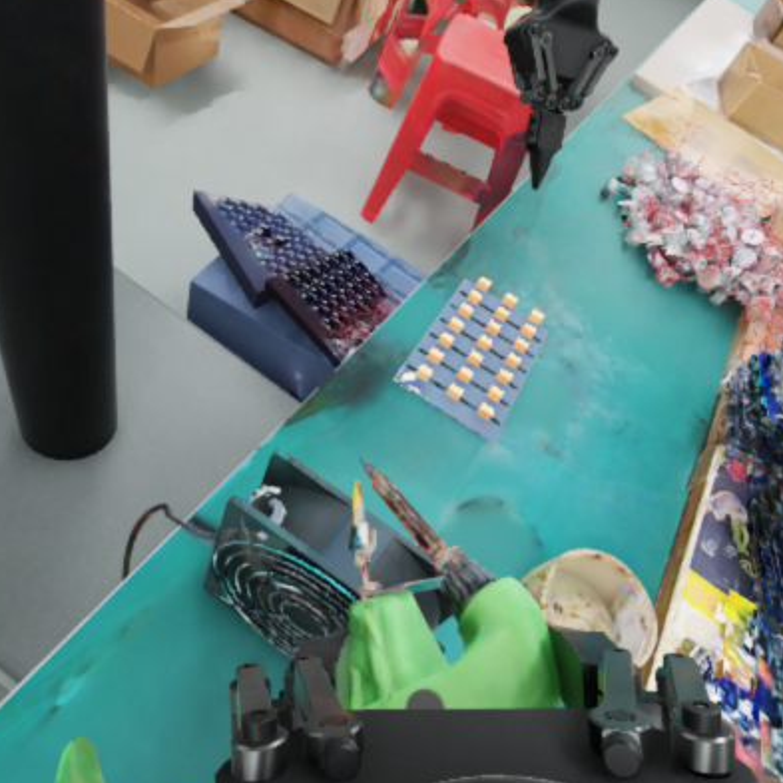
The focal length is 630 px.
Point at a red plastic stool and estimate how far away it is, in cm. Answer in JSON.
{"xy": [473, 96], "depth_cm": 152.0}
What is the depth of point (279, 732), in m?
0.112
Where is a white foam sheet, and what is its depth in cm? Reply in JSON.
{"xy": [694, 70], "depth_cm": 111.7}
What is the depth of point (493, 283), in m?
0.629
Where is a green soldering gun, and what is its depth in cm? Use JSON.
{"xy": [524, 676], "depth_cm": 18.8}
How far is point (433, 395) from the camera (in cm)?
51.7
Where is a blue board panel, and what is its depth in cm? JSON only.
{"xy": [517, 377], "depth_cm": 56.1}
